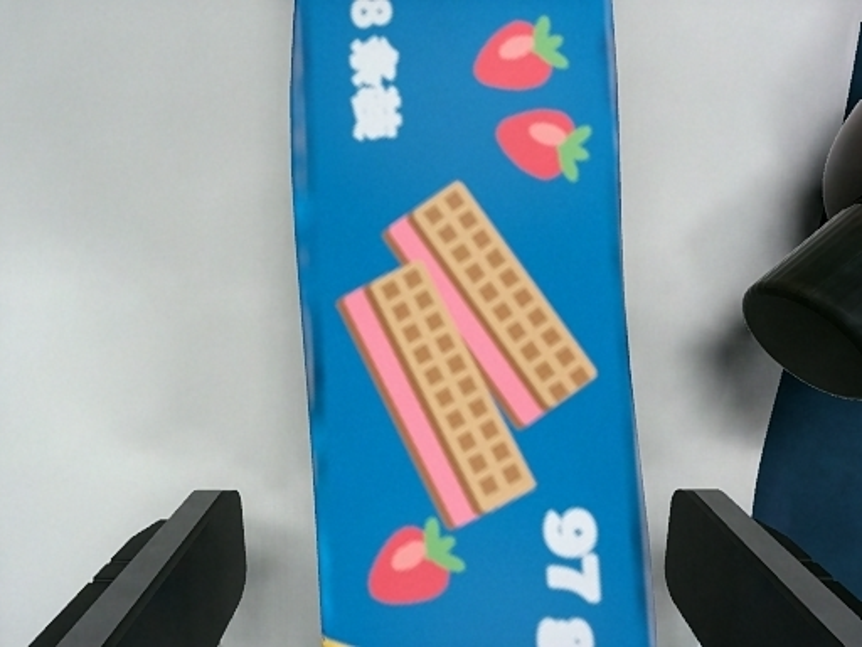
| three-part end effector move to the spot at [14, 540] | 0.103 metres to the left, 0.017 metres down and 0.020 metres forward |
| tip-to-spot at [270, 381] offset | 0.043 metres to the left, 0.019 metres up and 0.029 metres forward |
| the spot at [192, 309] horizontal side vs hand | left |
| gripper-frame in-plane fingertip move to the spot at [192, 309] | 0.062 metres to the left and 0.036 metres up |
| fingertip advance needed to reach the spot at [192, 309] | 0.033 metres |
